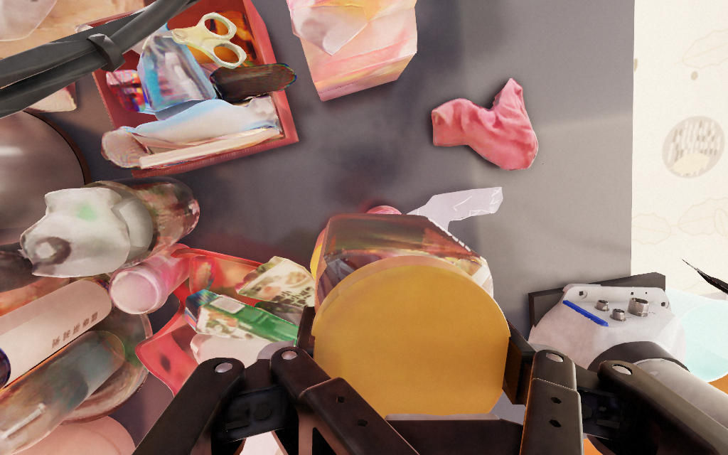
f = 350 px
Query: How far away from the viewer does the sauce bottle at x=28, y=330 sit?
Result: 36.6 centimeters
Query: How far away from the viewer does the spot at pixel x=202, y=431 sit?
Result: 8.0 centimeters
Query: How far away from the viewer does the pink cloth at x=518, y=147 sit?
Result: 45.7 centimeters
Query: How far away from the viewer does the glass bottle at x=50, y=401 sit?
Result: 38.8 centimeters
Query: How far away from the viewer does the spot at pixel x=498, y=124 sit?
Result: 45.5 centimeters
